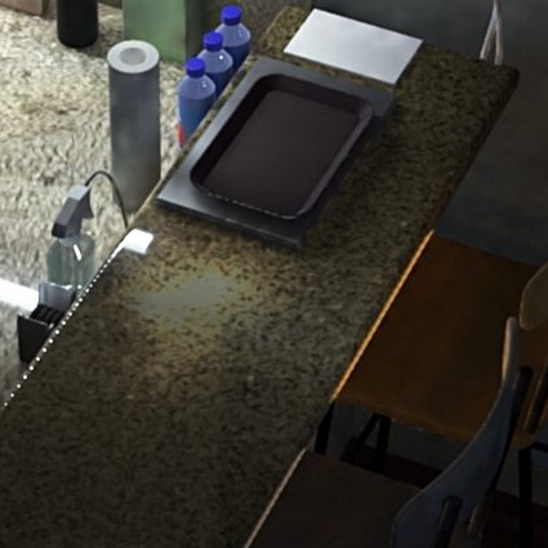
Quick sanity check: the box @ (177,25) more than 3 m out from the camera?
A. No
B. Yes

B.

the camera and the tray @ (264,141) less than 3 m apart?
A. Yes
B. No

B.

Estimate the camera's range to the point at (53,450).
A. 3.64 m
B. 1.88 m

A.

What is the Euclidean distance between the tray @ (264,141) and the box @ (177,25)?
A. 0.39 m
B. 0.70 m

A.

